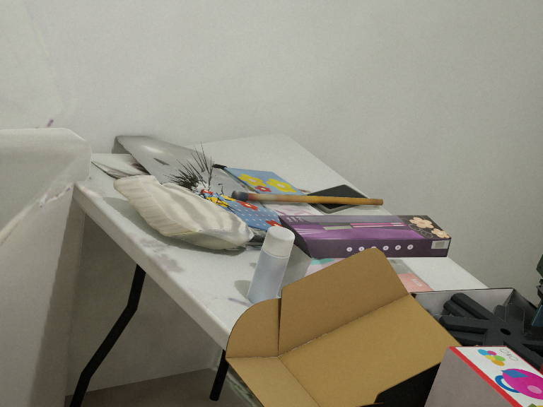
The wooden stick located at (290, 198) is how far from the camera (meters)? 3.15
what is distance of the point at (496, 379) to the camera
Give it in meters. 2.23
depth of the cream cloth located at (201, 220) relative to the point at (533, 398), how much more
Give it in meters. 0.62
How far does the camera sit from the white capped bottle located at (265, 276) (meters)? 2.68
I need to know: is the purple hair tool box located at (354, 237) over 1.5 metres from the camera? yes
